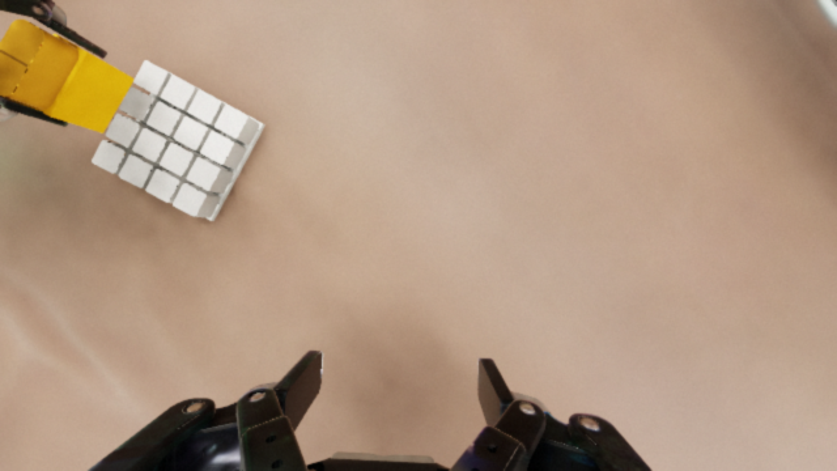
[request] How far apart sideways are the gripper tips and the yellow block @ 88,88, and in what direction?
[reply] 28.3 cm to the left
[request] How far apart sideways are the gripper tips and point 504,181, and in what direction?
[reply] 10.9 cm to the right
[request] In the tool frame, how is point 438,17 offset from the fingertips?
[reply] 3.0 cm to the right, then 32.9 cm up, then 15.3 cm forward
